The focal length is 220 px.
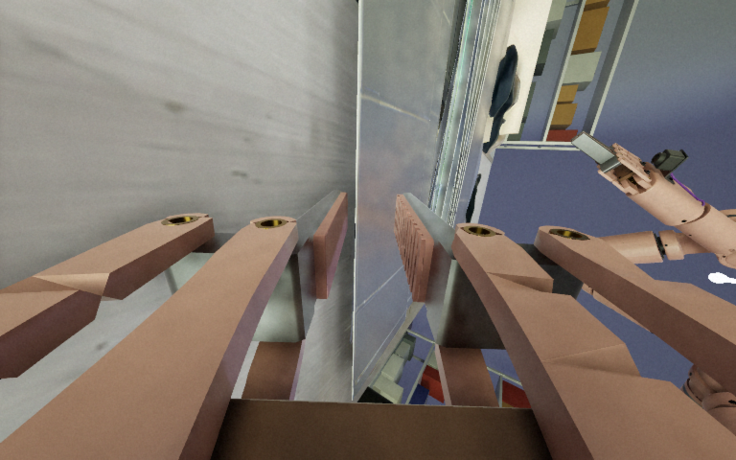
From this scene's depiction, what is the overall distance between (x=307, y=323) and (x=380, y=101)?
10.4 cm

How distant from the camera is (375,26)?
92mm

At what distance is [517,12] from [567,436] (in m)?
0.602

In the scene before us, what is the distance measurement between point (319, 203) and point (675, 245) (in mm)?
702

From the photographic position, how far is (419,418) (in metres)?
0.017

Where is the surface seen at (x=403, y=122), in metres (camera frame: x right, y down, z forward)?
(0.022, -0.066, 0.133)

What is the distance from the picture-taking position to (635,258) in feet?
1.517

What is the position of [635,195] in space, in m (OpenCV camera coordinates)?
(0.436, -0.055, 0.355)

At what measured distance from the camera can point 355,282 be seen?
0.409ft

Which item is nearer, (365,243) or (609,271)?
(609,271)

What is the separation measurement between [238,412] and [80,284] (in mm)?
26

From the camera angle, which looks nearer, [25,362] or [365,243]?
[25,362]

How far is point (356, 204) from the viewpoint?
10.9 centimetres

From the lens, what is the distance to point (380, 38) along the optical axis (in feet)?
0.317

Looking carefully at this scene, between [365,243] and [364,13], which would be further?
[365,243]

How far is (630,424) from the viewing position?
0.53 inches

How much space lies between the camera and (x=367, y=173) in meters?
0.111
